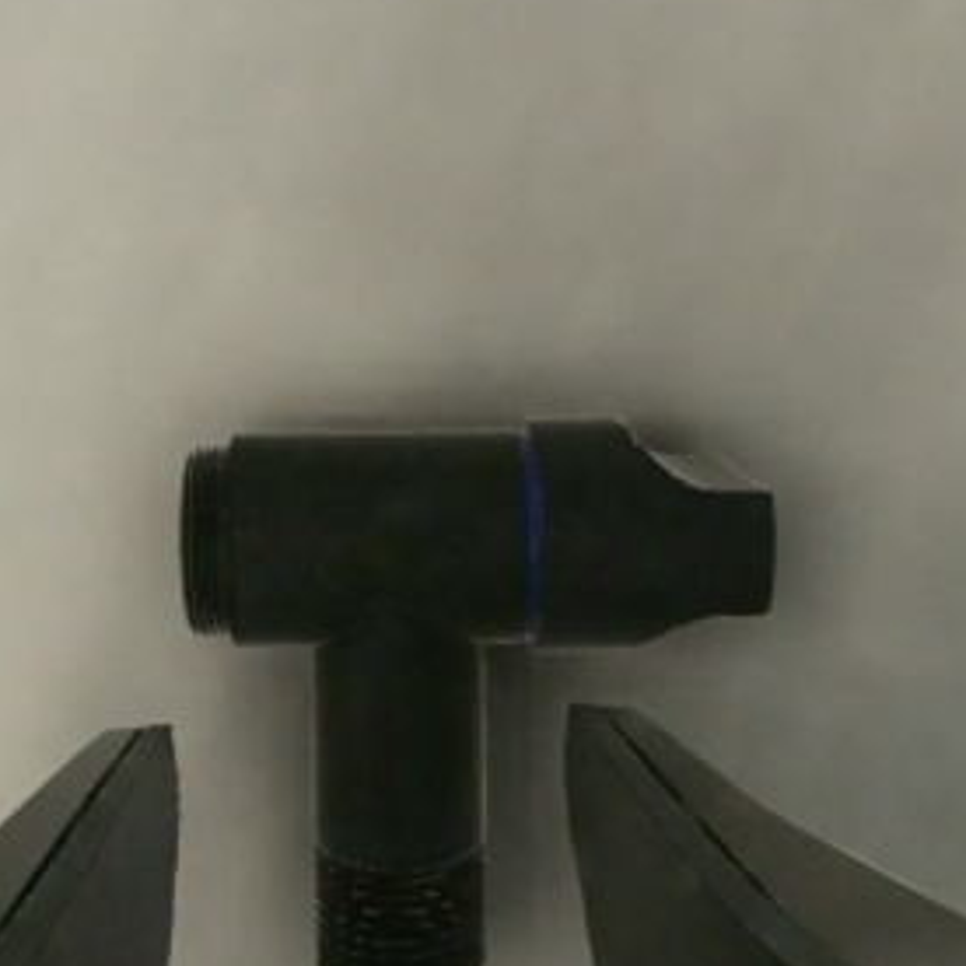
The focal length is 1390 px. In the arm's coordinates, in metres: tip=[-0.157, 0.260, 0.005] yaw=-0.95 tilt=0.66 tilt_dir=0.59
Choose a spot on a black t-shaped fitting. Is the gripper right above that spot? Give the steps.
Black t-shaped fitting: at (428, 596)
Going straight down, the gripper lands at: (365, 678)
Error right in the image ≈ 0.006 m
Error up in the image ≈ 0.009 m
Image right, in the arm's axes = (cos(yaw), sin(yaw)) = (cos(-0.95), sin(-0.95)) = (0.582, -0.813)
Image up, in the arm's axes = (-sin(yaw), cos(yaw)) = (0.813, 0.582)
Move = error right × image right + error up × image up = 0.006 × (0.582, -0.813) + 0.009 × (0.813, 0.582) = (0.011, 0.000) m
New position = tip + move = (-0.157, 0.260) + (0.011, 0.000) = (-0.146, 0.260) m
Length of the move = √(0.011² + 0.000²) = 0.011 m
Lined up (within 0.02 m)? 0.011 < 0.02, so yes
